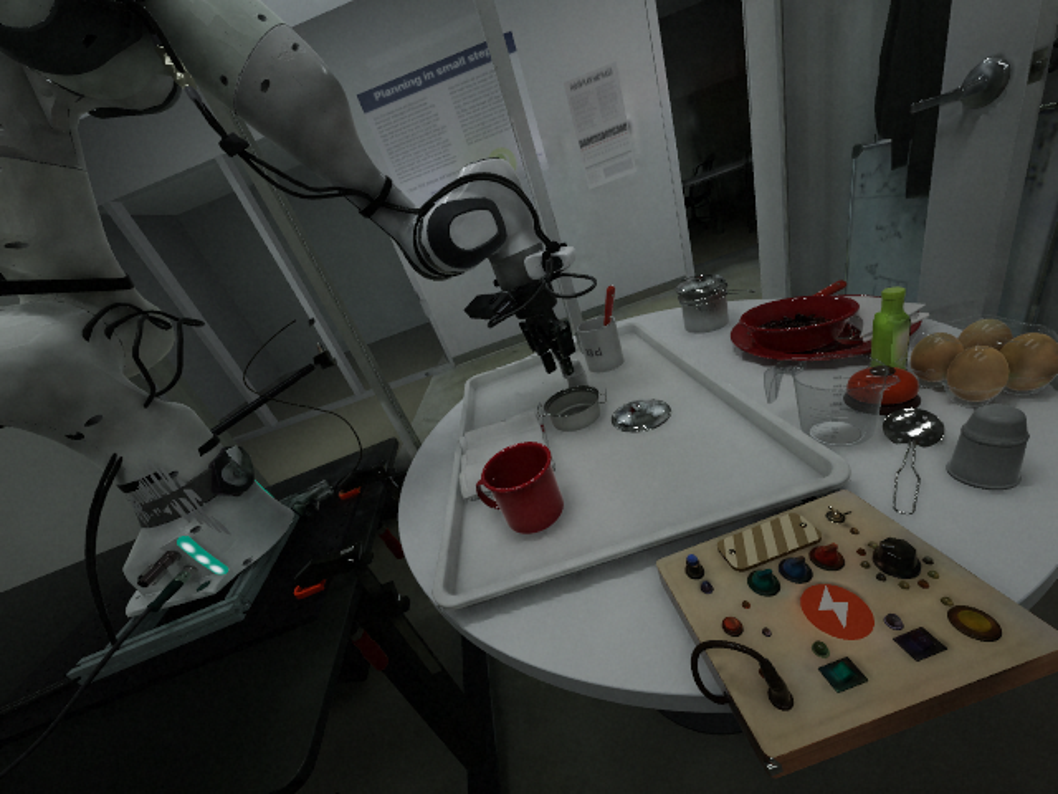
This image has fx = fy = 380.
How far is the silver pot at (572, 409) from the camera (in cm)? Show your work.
True size ≈ 10.0 cm
Opposite edges: (544, 408), (600, 408)
Apparent size = 600 - 544 = 56 px
Depth = focal length × true size / apparent size = 380 × 10.0 / 56 = 67.9 cm
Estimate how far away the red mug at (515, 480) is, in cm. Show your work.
True size ≈ 11.4 cm
Opposite edges: (506, 446), (530, 534)
Apparent size = √((530 - 506)² + (534 - 446)²) = 91 px
Depth = focal length × true size / apparent size = 380 × 11.4 / 91 = 47.6 cm
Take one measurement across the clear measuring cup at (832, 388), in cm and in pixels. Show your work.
True size ≈ 11.1 cm
Opposite edges: (832, 353), (832, 446)
Apparent size = 446 - 353 = 93 px
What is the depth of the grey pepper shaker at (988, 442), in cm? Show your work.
True size ≈ 7.7 cm
Opposite edges: (980, 487), (996, 403)
Apparent size = √((996 - 980)² + (487 - 403)²) = 86 px
Depth = focal length × true size / apparent size = 380 × 7.7 / 86 = 34.0 cm
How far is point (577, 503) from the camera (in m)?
0.489
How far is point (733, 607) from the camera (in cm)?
30.0
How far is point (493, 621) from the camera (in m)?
0.390
